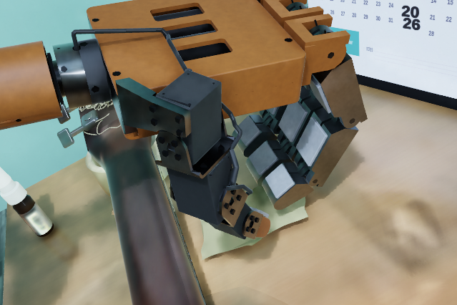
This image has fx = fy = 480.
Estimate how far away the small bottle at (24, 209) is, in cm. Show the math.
Real size ≈ 2.3 cm
Endpoints: (19, 215), (34, 201)
Size in the image = sqrt((34 - 19)^2 + (215 - 201)^2) = 21 px
Distance = focal length * real size / size in the image = 480 * 2.3 / 21 = 52.6 cm
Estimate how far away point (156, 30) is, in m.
0.314
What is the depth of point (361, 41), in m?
0.513
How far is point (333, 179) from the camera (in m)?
0.459
